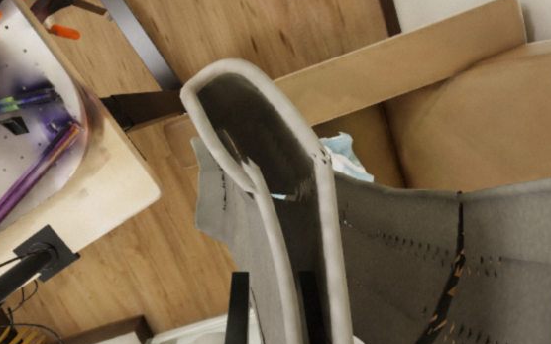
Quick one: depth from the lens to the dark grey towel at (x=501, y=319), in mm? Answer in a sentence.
The estimated depth of the dark grey towel at (x=501, y=319) from the camera is 120 mm.

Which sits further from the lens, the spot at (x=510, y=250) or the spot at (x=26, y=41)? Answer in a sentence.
As for the spot at (x=26, y=41) and the spot at (x=510, y=250), the farther away is the spot at (x=26, y=41).

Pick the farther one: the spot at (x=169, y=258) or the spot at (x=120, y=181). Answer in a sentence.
Of the spot at (x=169, y=258) and the spot at (x=120, y=181), the one farther from the camera is the spot at (x=169, y=258).

